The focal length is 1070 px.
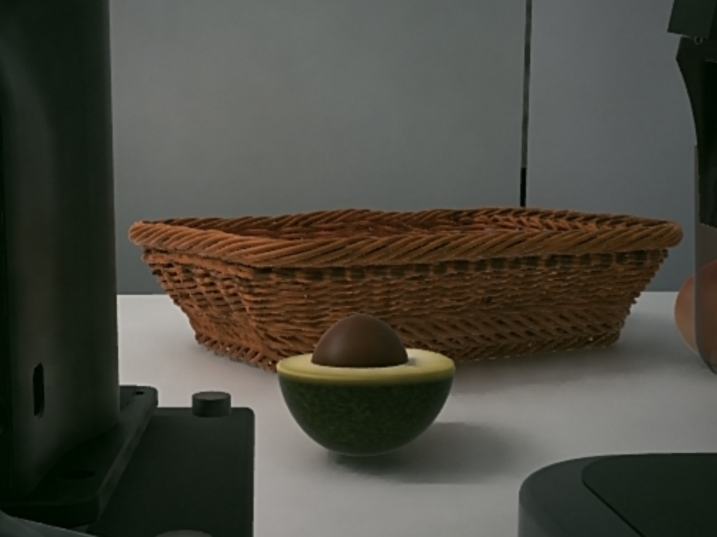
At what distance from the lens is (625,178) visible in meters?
1.032

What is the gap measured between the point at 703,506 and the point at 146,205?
0.762m

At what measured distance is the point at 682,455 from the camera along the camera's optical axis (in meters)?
0.295

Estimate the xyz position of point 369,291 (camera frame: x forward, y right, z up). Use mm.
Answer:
(522, 5, -11)

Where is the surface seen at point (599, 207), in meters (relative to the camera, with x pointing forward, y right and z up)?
(1.035, 0.228, 0.058)

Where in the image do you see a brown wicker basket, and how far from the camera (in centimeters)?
(485, 284), 56.8 centimeters

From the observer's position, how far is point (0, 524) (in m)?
0.137

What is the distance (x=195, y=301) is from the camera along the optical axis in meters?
0.574

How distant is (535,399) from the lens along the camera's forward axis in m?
0.498

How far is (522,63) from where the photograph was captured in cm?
102.1

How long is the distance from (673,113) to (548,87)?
0.119 metres

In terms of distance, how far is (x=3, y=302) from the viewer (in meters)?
0.145

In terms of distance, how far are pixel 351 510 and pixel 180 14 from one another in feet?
2.288

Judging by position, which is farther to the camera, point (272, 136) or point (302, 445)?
point (272, 136)

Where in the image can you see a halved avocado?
(328,386)

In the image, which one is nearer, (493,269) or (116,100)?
(493,269)

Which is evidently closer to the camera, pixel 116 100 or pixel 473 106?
pixel 116 100

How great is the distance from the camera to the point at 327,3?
974 mm

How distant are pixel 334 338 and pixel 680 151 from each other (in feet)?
2.388
